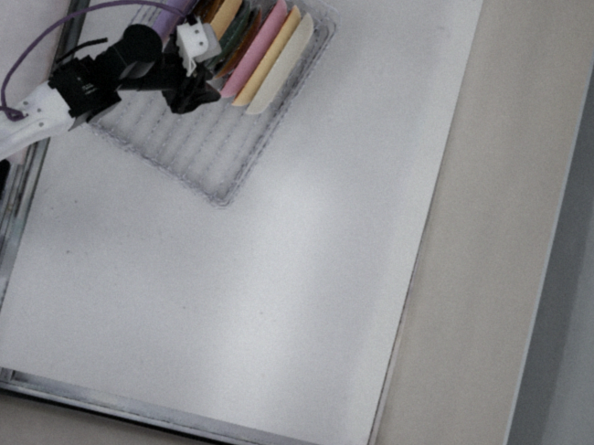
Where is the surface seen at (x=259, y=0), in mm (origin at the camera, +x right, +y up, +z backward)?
(-68, 407, -1531)

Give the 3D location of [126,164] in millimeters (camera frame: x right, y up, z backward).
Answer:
(-305, 105, -1501)

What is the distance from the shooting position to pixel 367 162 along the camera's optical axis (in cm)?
154.8

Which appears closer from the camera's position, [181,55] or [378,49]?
[181,55]

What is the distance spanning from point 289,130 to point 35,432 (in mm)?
674

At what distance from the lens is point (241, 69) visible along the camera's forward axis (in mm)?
1337

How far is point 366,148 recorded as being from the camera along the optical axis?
1.548 m

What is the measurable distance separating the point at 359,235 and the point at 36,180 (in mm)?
591

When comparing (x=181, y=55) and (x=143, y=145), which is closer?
(x=181, y=55)

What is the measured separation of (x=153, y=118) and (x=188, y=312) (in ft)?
1.167

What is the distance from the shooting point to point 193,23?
1173 mm

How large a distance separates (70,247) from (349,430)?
60.2 cm

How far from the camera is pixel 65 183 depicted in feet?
4.887

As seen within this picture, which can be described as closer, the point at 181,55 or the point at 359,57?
the point at 181,55

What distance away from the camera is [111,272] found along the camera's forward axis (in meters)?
1.496

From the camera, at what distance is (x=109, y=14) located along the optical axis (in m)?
1.502

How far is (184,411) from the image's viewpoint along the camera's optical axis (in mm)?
1507

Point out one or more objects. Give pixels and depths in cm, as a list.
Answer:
- cream plate (301, 39): 134.0 cm
- white wire dish rack (101, 132): 141.9 cm
